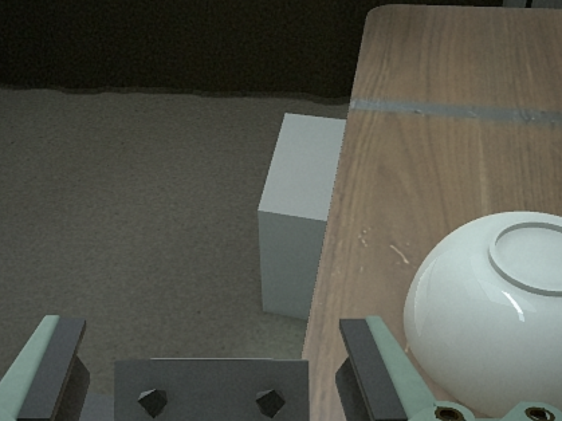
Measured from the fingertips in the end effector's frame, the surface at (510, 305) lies 0.16 metres to the right, 0.06 metres down and 0.15 metres forward.
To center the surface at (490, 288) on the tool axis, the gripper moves 0.15 metres to the right and 0.06 metres down.
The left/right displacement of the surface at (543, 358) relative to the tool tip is 0.17 metres to the right.
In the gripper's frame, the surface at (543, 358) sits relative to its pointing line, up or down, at 0.08 metres down.
